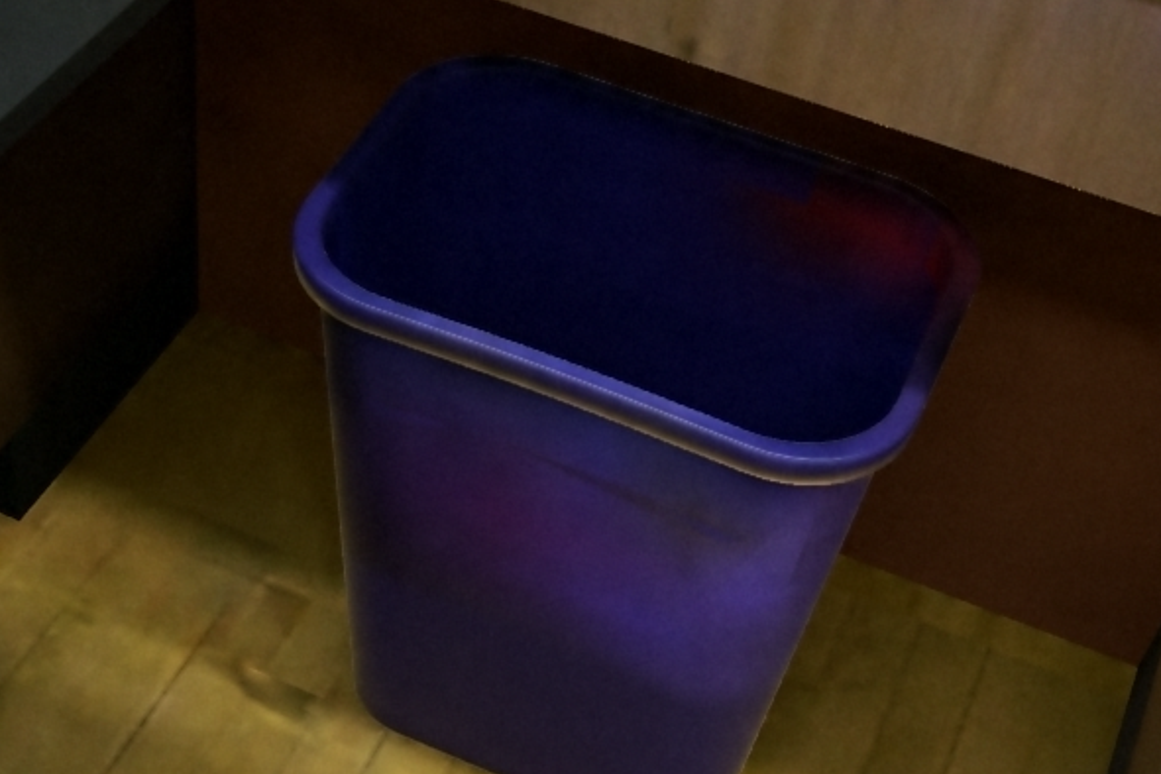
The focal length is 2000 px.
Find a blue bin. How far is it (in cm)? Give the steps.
Location: (545, 600)
Edge pixels: (322, 318), (844, 539)
Apparent size = √((844 − 322)² + (539 − 318)²) = 567 px
True size ≈ 33.9 cm
Depth = focal length × true size ÷ apparent size = 2000 × 33.9 ÷ 567 = 119.6 cm
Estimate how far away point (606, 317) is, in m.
1.42
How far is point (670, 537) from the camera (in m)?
1.21
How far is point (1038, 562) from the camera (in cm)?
165.0
